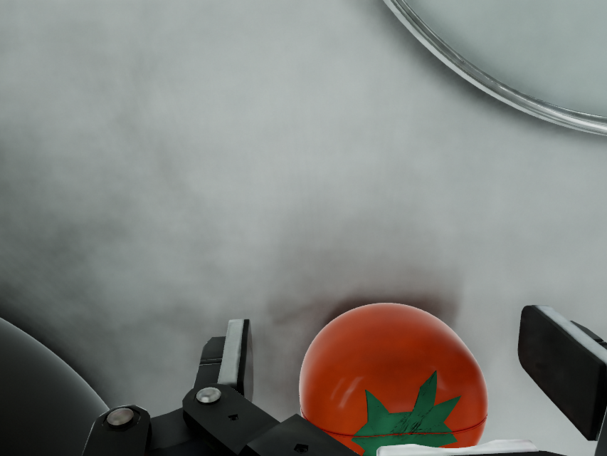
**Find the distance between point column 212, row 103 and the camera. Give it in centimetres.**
16 centimetres.

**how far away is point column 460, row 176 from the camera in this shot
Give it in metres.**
0.17 metres.

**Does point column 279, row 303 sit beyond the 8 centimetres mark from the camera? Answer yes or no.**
Yes.

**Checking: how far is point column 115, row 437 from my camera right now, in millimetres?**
96 millimetres.

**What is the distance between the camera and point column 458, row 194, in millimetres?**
170 millimetres.

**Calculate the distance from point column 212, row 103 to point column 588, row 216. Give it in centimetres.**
13 centimetres.

